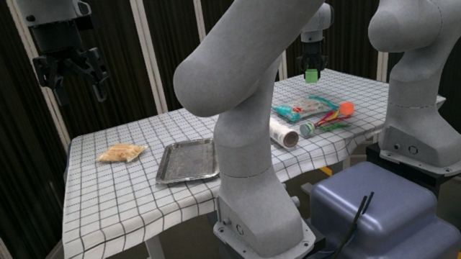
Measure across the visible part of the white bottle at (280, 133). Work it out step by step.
Actual size: about 5.8 cm
Edge pixels: (276, 141), (286, 125)
Size in pixels = sqrt((286 - 276)^2 + (141 - 125)^2) = 19 px
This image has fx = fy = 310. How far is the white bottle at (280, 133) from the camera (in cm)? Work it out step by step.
Distance from the camera = focal length * actual size / size in pixels = 310 * 5.8 / 19 = 94.6 cm
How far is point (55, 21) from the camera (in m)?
0.555
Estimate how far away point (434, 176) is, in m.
0.722
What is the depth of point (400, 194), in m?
0.673
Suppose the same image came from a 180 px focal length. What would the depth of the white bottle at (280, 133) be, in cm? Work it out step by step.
Distance from the camera = focal length * actual size / size in pixels = 180 * 5.8 / 19 = 54.9 cm
